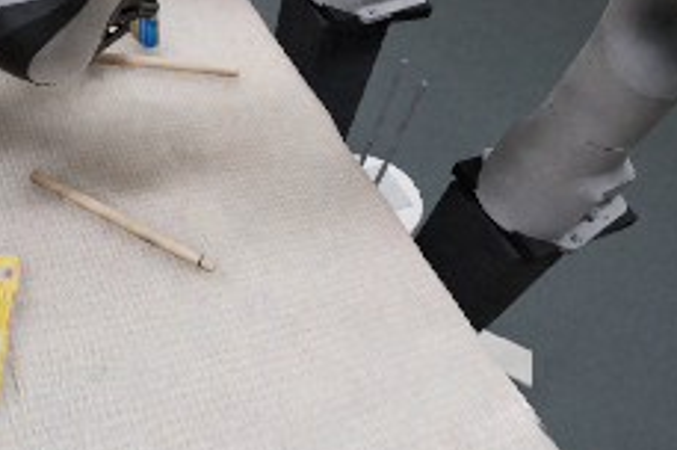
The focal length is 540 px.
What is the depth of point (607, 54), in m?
0.528
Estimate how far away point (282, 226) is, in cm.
64.3
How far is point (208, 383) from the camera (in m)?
0.523
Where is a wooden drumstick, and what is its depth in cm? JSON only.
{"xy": [96, 205], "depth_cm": 59.2}
